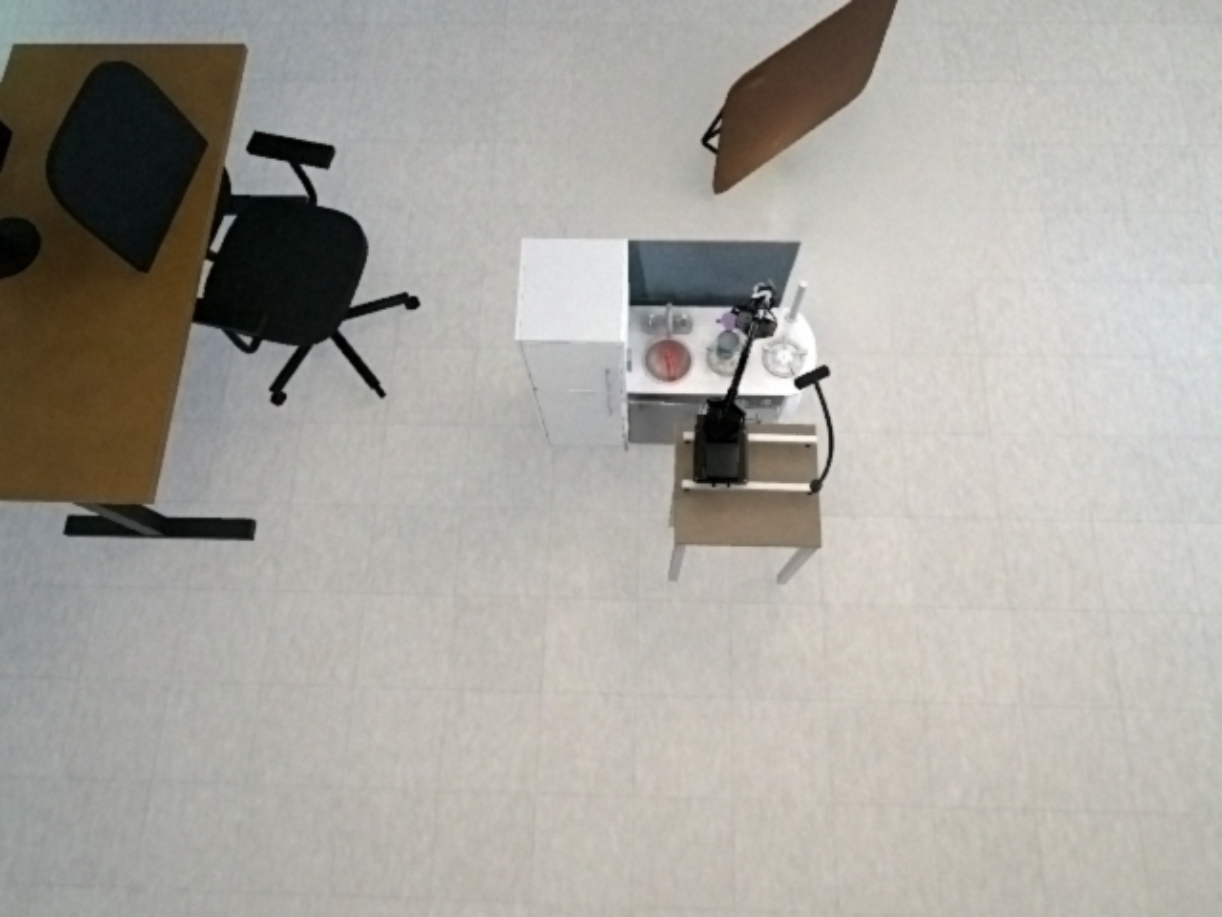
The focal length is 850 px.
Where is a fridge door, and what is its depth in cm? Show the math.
Pixel: (562, 423)
Endpoints: (542, 416), (621, 416)
Span in pixels = 621 - 542 = 79 px
True span ≈ 25.8 cm
Distance = focal length * true span / span in pixels = 850 * 25.8 / 79 = 277.6 cm
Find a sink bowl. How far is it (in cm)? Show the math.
Pixel: (653, 362)
Endpoints: (649, 342), (685, 378)
Span in pixels = sqrt((685 - 649)^2 + (378 - 342)^2) = 51 px
True span ≈ 15.6 cm
Distance = focal length * true span / span in pixels = 850 * 15.6 / 51 = 260.0 cm
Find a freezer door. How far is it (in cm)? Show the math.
Pixel: (577, 373)
Endpoints: (527, 365), (620, 368)
Span in pixels = sqrt((620 - 527)^2 + (368 - 365)^2) = 93 px
True span ≈ 26.0 cm
Distance = focal length * true span / span in pixels = 850 * 26.0 / 93 = 237.6 cm
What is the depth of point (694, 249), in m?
2.422
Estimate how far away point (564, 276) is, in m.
2.282
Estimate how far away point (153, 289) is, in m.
2.452
